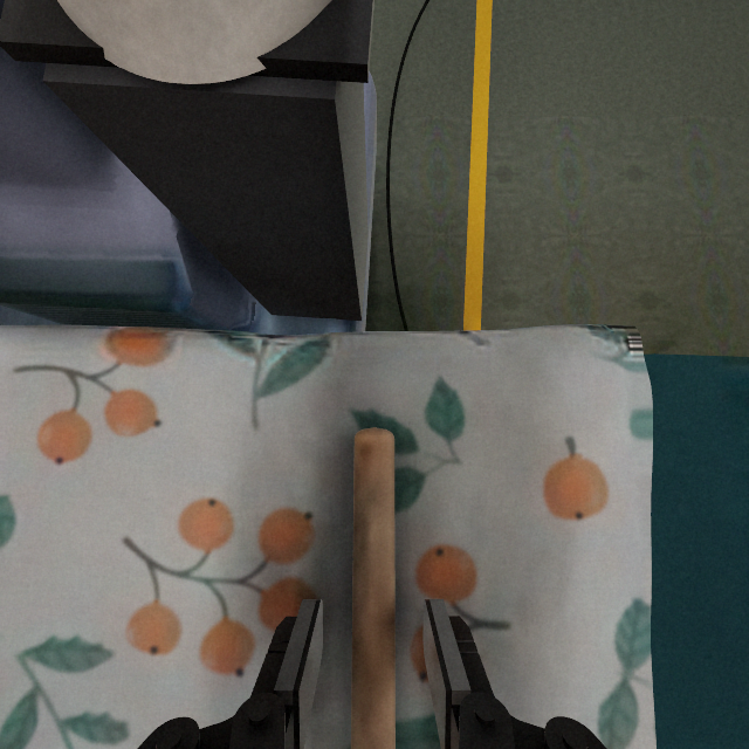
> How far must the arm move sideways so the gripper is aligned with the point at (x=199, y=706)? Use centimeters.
left: 6.6
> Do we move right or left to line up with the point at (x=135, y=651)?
left
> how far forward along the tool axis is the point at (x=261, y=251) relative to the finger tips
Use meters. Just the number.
0.224
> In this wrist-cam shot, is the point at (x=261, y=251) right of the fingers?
no
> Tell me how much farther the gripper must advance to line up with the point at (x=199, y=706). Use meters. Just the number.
0.008
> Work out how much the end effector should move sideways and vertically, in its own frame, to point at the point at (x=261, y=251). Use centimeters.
left: 10.5, up: 19.1
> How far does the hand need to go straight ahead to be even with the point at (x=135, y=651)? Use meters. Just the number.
0.011
